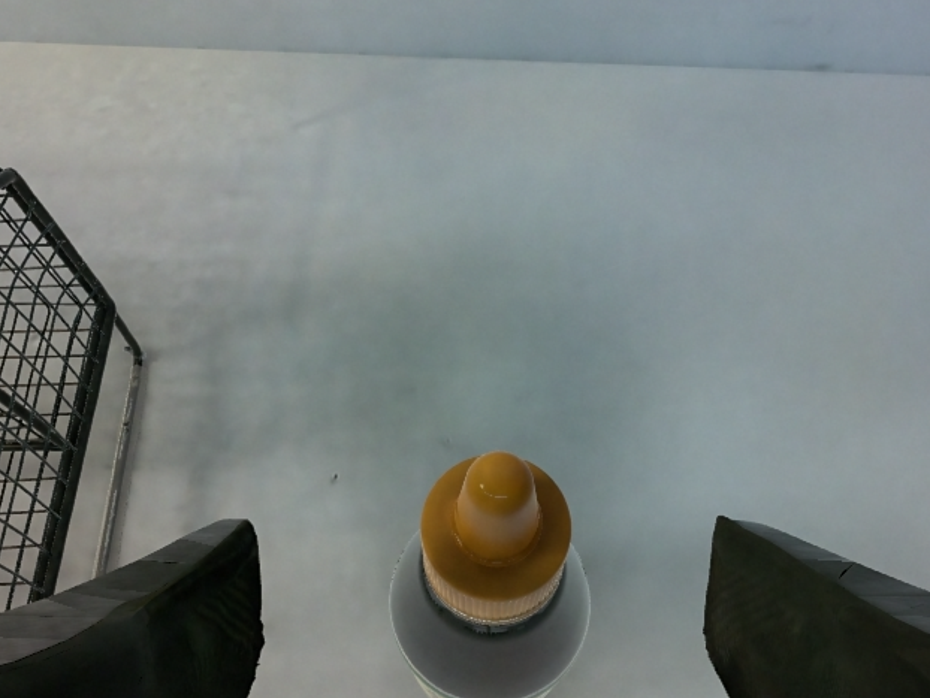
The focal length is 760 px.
the black wire rack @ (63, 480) left/right of gripper: Left
forward gap from the jaw tips along the tool axis to the black wire rack: 141 millimeters
tool tip to pixel (343, 335): 243 millimeters
lateral move to align with pixel (857, 48): Right 206 millimeters
pixel (924, 141) from gripper fingertips: 400 millimeters
end effector approach distance pixel (857, 48): 333 millimeters
